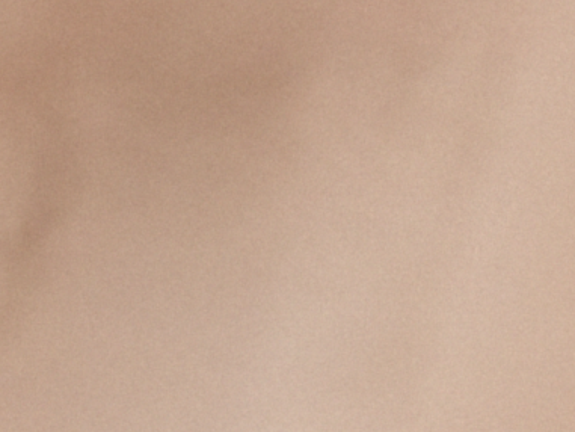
How far is the spot at pixel 198,343 from me, looking through this camera (inches)? No need to be exact. Return JSON. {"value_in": 11}
Is the camera more than 9 inches away from the spot at pixel 381,405? Return JSON. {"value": true}
From the camera, how far is the spot at pixel 46,77 (inches)? No need to be exact. Return JSON. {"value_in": 10}
Need depth of the spot at pixel 267,97 from the camera. I need it in inches. No need to be exact. Return JSON. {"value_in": 11}
How far from the camera would you say the spot at pixel 462,290 is (inches)? No need to be exact. Return JSON. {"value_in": 11}
Based on this photo, what's the distance between the spot at pixel 65,413 and the spot at pixel 228,79 (inches)? No need to be exact. Return JSON. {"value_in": 4}
